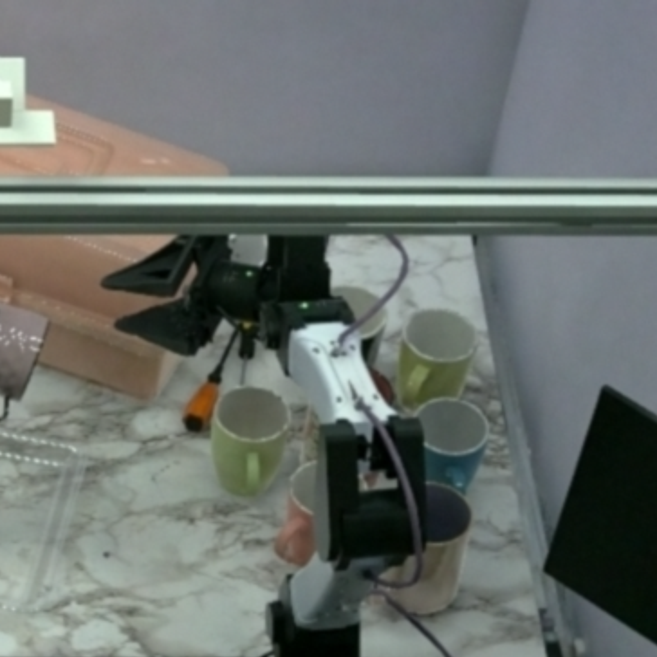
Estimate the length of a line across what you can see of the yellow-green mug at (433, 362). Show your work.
Real size ~ 8.4 cm
Opposite edges: (397, 362), (472, 362)
Size in the image = 472 - 397 = 75 px
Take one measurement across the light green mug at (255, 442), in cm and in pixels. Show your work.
Real size ~ 8.0 cm
Opposite edges: (211, 442), (286, 442)
Size in the image = 286 - 211 = 75 px
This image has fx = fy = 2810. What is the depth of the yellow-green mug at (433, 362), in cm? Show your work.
Distance from the camera = focal length * real size / size in the image = 2810 * 8.4 / 75 = 314.7 cm
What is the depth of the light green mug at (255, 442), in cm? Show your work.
Distance from the camera = focal length * real size / size in the image = 2810 * 8.0 / 75 = 299.7 cm
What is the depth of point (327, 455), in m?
2.470
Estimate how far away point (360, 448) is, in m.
2.481
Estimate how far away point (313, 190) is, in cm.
196.2
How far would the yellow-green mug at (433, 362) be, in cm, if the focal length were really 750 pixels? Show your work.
Distance from the camera = focal length * real size / size in the image = 750 * 8.4 / 75 = 84.0 cm
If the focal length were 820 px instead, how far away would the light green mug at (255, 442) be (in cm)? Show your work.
Distance from the camera = focal length * real size / size in the image = 820 * 8.0 / 75 = 87.5 cm
